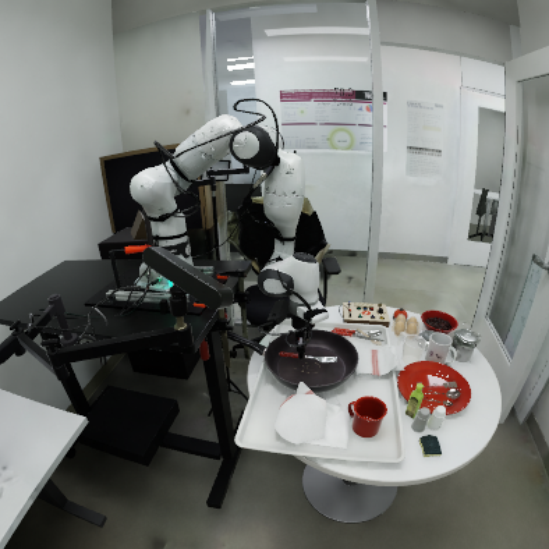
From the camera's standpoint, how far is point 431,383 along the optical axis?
97.6 centimetres

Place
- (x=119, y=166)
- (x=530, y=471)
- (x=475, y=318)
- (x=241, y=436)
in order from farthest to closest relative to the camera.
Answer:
(x=475, y=318) → (x=119, y=166) → (x=530, y=471) → (x=241, y=436)

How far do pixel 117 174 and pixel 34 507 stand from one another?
81.57 inches

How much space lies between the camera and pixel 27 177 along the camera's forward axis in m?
1.370

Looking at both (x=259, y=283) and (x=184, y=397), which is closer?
(x=259, y=283)

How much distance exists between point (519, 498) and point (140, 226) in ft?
8.179

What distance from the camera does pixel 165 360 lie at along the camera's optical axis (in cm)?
204.6

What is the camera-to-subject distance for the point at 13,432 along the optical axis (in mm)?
742

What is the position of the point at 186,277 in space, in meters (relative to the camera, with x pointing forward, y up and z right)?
(0.467, -0.004, -0.127)

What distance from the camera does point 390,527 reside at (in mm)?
1105

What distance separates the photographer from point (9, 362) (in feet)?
4.118

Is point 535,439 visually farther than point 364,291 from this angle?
No

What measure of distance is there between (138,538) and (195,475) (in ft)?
1.450

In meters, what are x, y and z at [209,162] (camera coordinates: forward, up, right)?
(0.882, 0.315, -0.175)

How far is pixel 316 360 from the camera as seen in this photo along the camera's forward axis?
111.4 centimetres

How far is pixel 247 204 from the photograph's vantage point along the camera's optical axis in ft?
2.828

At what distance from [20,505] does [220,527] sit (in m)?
0.919
